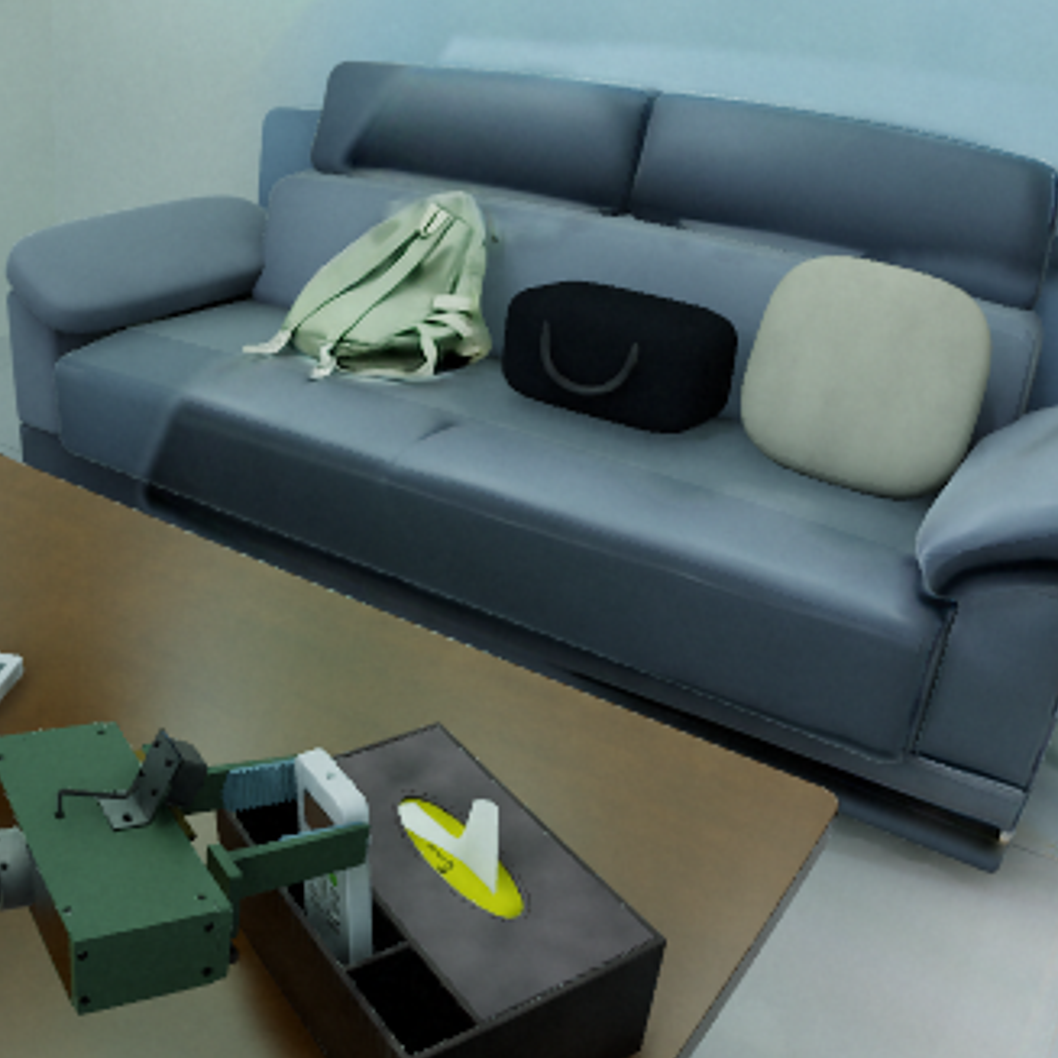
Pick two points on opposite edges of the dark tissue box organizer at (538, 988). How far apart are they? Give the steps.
Real size: about 18.5 cm
Edges: (307, 1028), (569, 845)
Apparent size = sqrt((569 - 307)^2 + (1028 - 845)^2) = 320 px
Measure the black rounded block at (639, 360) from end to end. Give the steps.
Real size: about 37.0 cm
Edges: (505, 329), (730, 381)
Apparent size = sqrt((730 - 505)^2 + (381 - 329)^2) = 231 px
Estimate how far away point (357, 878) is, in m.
0.559
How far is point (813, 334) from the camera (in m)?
1.587
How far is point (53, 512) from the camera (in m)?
1.203
